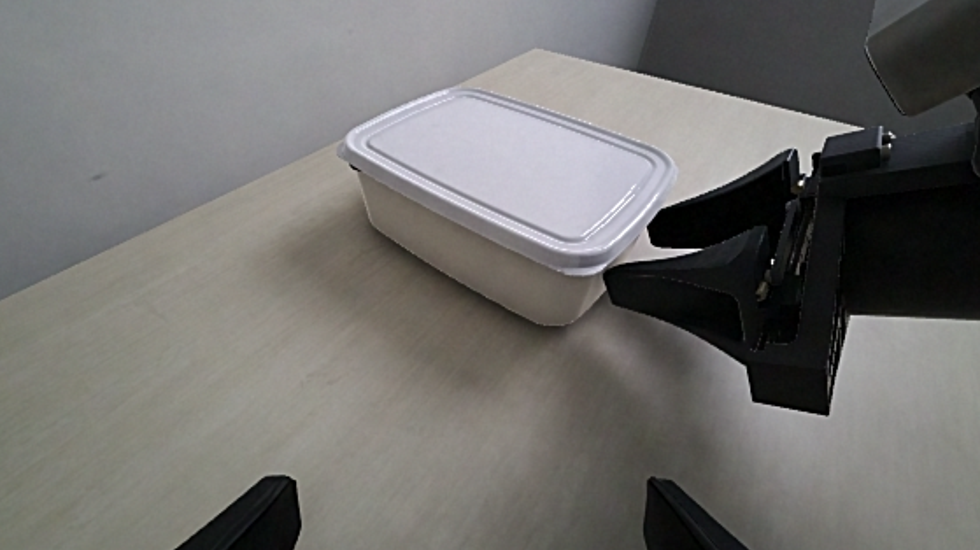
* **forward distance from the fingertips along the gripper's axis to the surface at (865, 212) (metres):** 0.046
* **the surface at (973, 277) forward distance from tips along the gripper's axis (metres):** 0.025
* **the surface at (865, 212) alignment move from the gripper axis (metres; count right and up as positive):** [0.135, 0.077]
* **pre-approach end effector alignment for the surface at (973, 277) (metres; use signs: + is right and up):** [0.152, 0.059]
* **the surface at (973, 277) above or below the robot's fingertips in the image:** above
